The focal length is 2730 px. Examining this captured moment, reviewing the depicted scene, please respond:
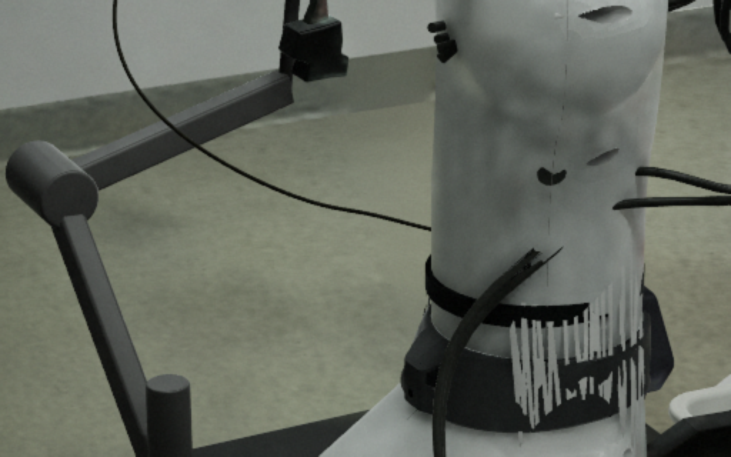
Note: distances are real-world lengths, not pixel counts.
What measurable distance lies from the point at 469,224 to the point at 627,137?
9.5 cm

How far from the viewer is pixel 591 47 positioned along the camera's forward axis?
1229 millimetres

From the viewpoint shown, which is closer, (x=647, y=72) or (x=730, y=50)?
(x=647, y=72)

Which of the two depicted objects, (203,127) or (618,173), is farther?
(203,127)

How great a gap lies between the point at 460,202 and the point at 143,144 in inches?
17.47

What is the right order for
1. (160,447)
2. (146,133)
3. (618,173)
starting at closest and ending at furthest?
1. (618,173)
2. (160,447)
3. (146,133)

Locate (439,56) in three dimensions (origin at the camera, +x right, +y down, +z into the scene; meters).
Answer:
(0.034, -0.080, 1.267)

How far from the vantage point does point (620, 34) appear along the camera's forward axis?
123.2cm

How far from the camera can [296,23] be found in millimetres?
1794

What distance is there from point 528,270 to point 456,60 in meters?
0.13

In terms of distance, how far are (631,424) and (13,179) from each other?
51.4 cm

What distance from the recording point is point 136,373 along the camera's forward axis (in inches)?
66.26

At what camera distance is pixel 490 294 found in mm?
1342

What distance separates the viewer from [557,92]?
4.074ft

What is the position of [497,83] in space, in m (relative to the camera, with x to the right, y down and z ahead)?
(0.060, -0.066, 1.248)

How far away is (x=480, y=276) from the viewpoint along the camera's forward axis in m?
1.36

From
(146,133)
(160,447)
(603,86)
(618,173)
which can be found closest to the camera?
(603,86)

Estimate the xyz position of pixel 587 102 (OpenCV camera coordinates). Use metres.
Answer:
(0.102, -0.058, 1.249)

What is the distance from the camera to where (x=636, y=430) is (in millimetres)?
1405

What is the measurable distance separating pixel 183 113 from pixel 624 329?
0.48 metres

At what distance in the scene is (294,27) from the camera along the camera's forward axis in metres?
1.79

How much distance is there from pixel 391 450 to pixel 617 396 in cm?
11.8
